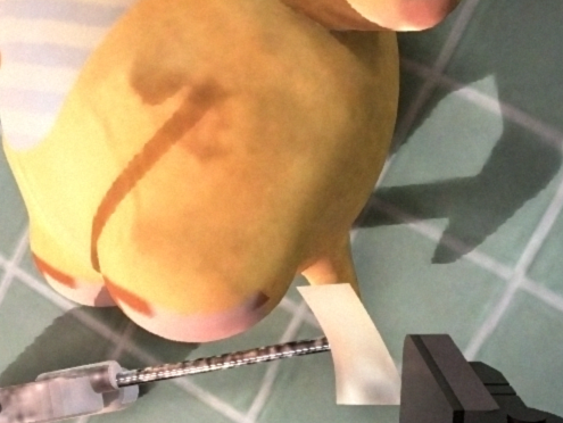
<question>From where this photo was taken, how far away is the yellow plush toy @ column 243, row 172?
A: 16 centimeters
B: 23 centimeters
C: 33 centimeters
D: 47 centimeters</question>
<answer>B</answer>
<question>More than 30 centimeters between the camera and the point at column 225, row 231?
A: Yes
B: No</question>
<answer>B</answer>
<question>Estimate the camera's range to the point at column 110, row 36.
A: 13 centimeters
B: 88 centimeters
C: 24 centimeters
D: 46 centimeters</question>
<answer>C</answer>
